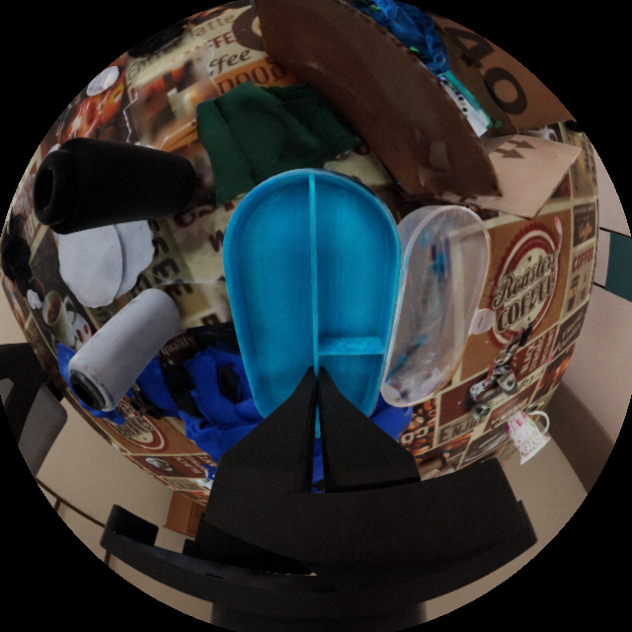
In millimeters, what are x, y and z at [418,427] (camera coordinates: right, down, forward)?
(151, 164, 280)

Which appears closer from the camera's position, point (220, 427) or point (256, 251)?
point (256, 251)

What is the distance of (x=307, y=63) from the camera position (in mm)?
71

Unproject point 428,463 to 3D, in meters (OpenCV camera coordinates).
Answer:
(0.217, 0.286, 0.330)

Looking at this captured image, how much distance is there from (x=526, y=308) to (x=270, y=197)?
0.32 m

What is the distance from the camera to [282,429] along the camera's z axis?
5.6cm

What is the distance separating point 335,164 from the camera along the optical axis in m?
0.13

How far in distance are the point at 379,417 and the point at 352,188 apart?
0.16 meters

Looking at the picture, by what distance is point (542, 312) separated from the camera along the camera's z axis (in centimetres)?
20.8

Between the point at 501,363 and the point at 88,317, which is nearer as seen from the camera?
the point at 88,317

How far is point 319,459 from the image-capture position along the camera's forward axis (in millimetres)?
148

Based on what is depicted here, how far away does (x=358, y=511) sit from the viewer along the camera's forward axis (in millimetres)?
32

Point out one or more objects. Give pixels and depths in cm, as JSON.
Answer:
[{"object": "dark green cloth", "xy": [255, 152], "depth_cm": 11.6}, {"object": "white thread spool", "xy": [109, 360], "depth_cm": 8.3}, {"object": "black thread spool", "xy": [95, 192], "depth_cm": 4.4}, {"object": "white mug", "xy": [534, 442], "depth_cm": 24.8}]

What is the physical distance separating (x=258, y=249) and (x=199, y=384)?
0.516ft

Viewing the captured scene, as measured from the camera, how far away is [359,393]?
0.405 feet

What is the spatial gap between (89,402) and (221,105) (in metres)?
0.21

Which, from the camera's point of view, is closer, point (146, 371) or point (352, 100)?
point (352, 100)

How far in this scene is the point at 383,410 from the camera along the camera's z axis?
16.4cm
